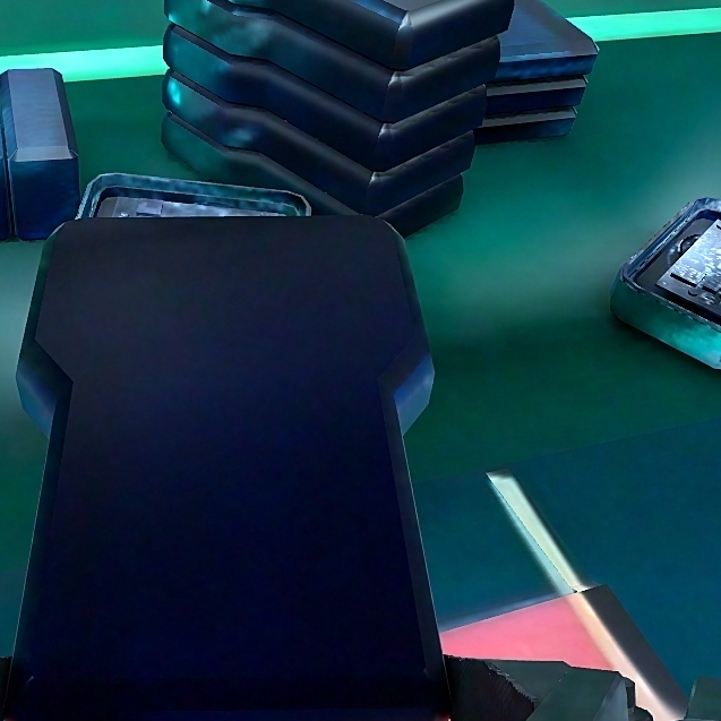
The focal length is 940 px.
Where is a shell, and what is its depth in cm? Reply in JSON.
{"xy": [276, 377], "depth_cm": 21.1}
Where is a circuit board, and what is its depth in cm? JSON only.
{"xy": [686, 283], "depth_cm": 42.1}
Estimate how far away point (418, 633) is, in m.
0.17
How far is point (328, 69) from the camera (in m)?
0.41
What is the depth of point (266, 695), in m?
0.16
